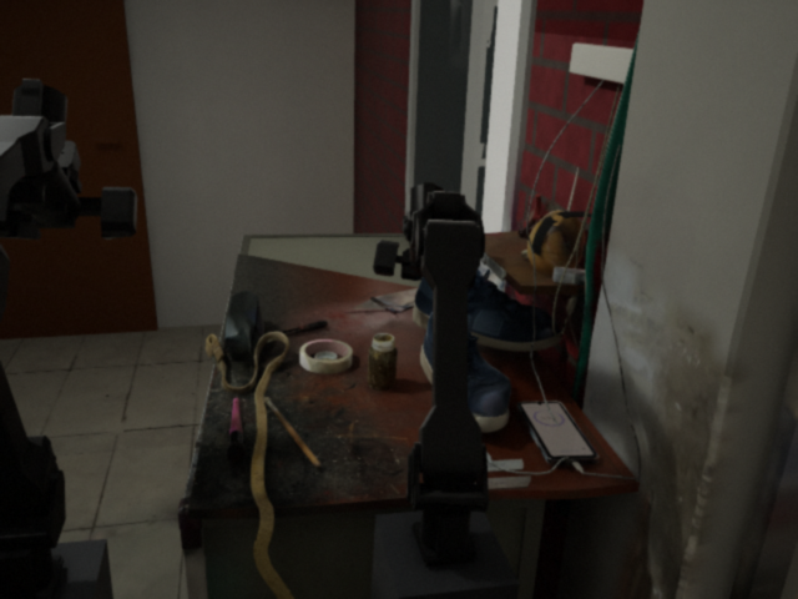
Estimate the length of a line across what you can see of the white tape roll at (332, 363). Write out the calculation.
Real size: about 9.1 cm
Opposite edges: (300, 356), (352, 356)
Size in pixels = 352 - 300 = 52 px
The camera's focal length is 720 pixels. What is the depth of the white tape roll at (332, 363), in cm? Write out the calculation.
Depth = focal length * real size / size in pixels = 720 * 9.1 / 52 = 126.0 cm
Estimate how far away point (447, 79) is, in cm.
208.9
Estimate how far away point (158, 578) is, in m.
2.245
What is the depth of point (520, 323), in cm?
133.2
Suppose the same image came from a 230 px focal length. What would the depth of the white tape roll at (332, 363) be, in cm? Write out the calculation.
Depth = focal length * real size / size in pixels = 230 * 9.1 / 52 = 40.2 cm
